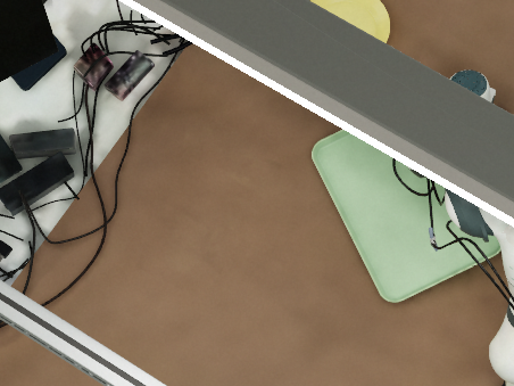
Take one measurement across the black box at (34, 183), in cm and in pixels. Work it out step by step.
True size ≈ 15.7 cm
Endpoints: (2, 204), (69, 163)
Apparent size = √((69 - 2)² + (204 - 163)²) = 79 px
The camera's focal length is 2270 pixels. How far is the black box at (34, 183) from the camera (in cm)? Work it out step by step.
Distance = focal length · true size / apparent size = 2270 · 15.7 / 79 = 451.1 cm
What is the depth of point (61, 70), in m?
4.65
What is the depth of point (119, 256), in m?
4.50
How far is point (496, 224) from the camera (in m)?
3.79
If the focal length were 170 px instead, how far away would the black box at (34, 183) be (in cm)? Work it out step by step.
Distance = focal length · true size / apparent size = 170 · 15.7 / 79 = 33.8 cm
